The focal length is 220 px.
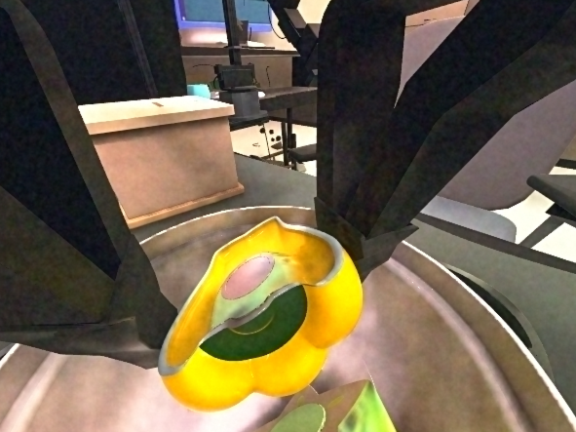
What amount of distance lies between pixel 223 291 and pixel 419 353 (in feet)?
0.230

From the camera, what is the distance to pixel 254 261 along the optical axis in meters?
0.063

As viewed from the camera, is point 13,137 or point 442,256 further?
point 442,256

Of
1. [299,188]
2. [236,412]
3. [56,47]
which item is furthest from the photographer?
[56,47]

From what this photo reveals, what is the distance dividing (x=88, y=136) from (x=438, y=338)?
0.109 m

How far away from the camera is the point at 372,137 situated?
0.208ft

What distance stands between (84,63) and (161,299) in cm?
71.8

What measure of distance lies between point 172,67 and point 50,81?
2.669ft

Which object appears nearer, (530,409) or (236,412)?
(530,409)

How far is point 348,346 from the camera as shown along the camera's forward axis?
0.100 m

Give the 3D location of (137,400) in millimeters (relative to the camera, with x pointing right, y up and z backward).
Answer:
(-55, -68, -76)

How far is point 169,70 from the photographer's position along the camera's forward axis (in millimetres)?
651

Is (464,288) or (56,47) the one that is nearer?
(464,288)

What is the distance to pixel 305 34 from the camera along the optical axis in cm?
42.3

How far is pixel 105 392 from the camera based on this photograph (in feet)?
0.216

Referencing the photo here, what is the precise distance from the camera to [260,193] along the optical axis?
305 millimetres

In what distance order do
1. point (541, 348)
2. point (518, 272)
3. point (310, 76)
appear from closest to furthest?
point (541, 348)
point (518, 272)
point (310, 76)

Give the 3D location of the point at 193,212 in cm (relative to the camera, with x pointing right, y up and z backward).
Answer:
(-11.8, 0.4, -26.6)

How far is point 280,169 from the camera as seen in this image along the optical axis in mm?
378

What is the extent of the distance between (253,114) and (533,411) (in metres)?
0.722

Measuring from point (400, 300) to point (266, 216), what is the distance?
0.063 m

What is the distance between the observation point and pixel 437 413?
0.219ft

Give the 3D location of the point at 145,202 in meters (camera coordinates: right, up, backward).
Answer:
(-0.158, 0.014, -0.236)
